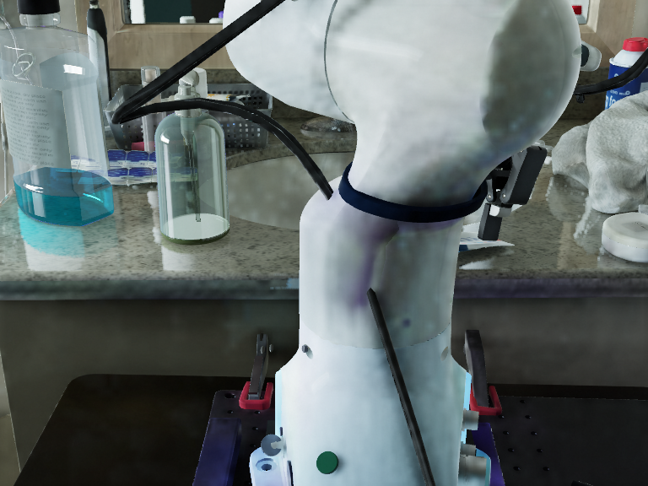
The clear soap bottle at (196, 189) and the spot at pixel (245, 172): which one is nearer to the camera?
(A) the spot at pixel (245, 172) (B) the clear soap bottle at (196, 189)
(B)
The mouthwash bottle at (62, 93) is how far from the camera?
(A) 3382 millimetres (B) 1747 millimetres (C) 6549 millimetres (D) 902 millimetres
(D)
Is the spot at pixel (240, 185) farther from the camera than the spot at pixel (370, 472), or is it the other way around?
(A) the spot at pixel (370, 472) (B) the spot at pixel (240, 185)
(B)
Find the depth of the spot at pixel (136, 242).
(A) 921 millimetres (B) 367 millimetres (C) 1459 millimetres (D) 581 millimetres
(A)
I'm wondering how far the mouthwash bottle at (62, 93) is from the clear soap bottle at (196, 189).
(A) 17 millimetres (B) 174 millimetres (C) 80 millimetres (D) 37 millimetres
(B)
Let me know the depth of the spot at pixel (261, 197).
(A) 1255 millimetres (B) 857 millimetres (C) 1839 millimetres
(A)
How far is the spot at pixel (445, 425) from where the picture was taken?
(A) 274 millimetres (B) 590 millimetres
(B)
the depth at the spot at pixel (288, 202)?
(A) 1279 millimetres (B) 3971 millimetres (C) 2254 millimetres
(A)
